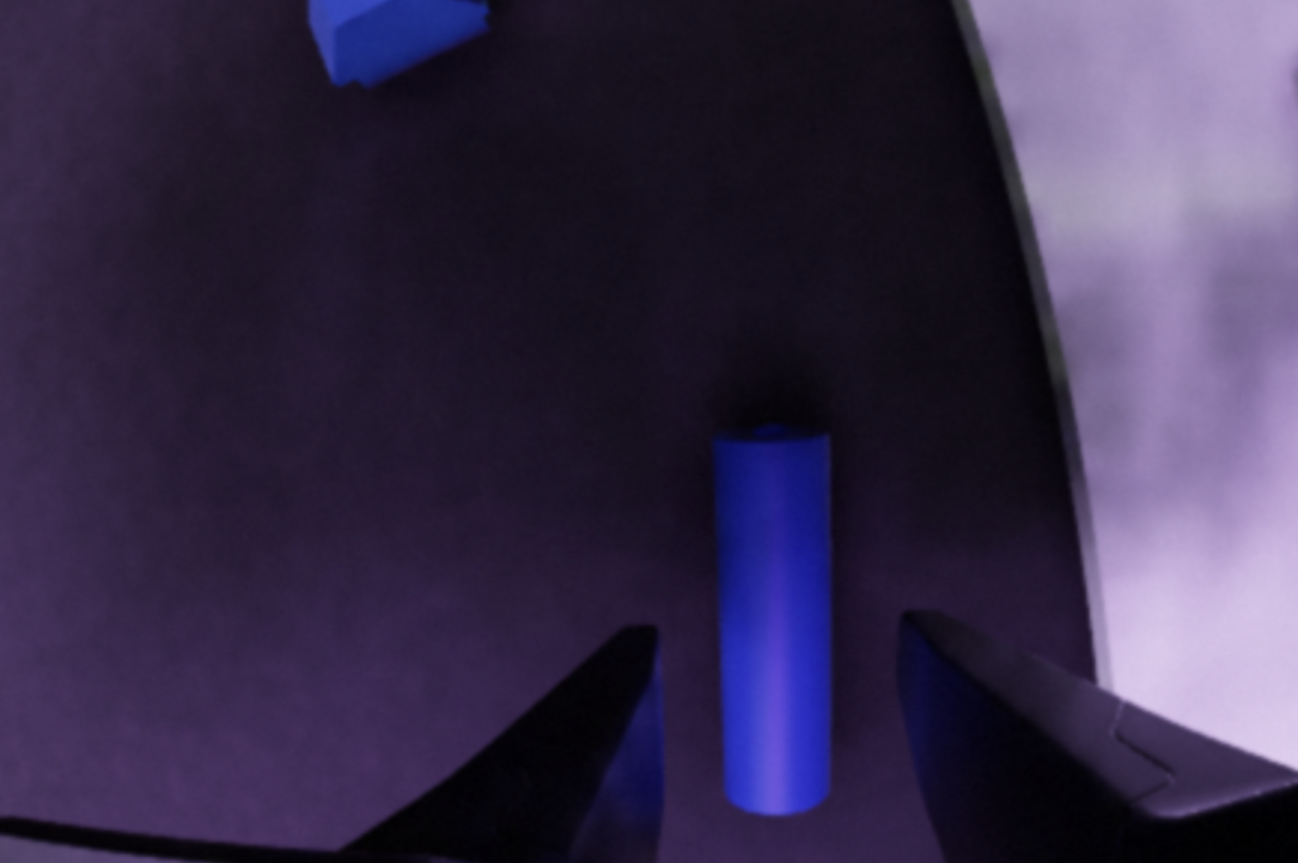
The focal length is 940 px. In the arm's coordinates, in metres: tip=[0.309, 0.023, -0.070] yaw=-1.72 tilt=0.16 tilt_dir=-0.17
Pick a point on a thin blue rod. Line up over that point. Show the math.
Thin blue rod: at (757, 575)
Where the gripper would land: (776, 649)
Offset right in the picture ≈ -0.001 m
Offset up in the picture ≈ 0.009 m
Picture right, in the arm's axes = (cos(yaw), sin(yaw)) = (cos(-1.72), sin(-1.72)) = (-0.149, -0.989)
Picture up, in the arm's axes = (-sin(yaw), cos(yaw)) = (0.989, -0.149)
Move = offset right × picture right + offset up × picture up = -0.001 × (-0.149, -0.989) + 0.009 × (0.989, -0.149) = (0.009, 0.000) m
Target = tip + move = (0.309, 0.023) + (0.009, 0.000) = (0.318, 0.023) m
Distance to move = √(0.009² + 0.000²) = 0.009 m
Lined up before moving (within 0.02 m)? 0.009 < 0.02, so yes
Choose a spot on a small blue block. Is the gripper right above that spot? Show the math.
Small blue block: at (388, 16)
Where the gripper would land: (776, 649)
Offset right in the picture ≈ -0.040 m
Offset up in the picture ≈ 0.077 m
Picture right, in the arm's axes = (cos(yaw), sin(yaw)) = (cos(-1.72), sin(-1.72)) = (-0.149, -0.989)
Picture up, in the arm's axes = (-sin(yaw), cos(yaw)) = (0.989, -0.149)
Move = offset right × picture right + offset up × picture up = -0.040 × (-0.149, -0.989) + 0.077 × (0.989, -0.149) = (0.082, 0.028) m
Target = tip + move = (0.309, 0.023) + (0.082, 0.028) = (0.391, 0.051) m
Distance to move = √(0.082² + 0.028²) = 0.087 m
Lined up (within 0.02 m)? 0.087 ≥ 0.02, so no
